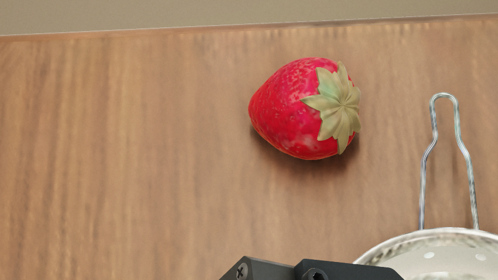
I'm wondering whether the red strawberry is less wide than 2 cm. True or false?
false

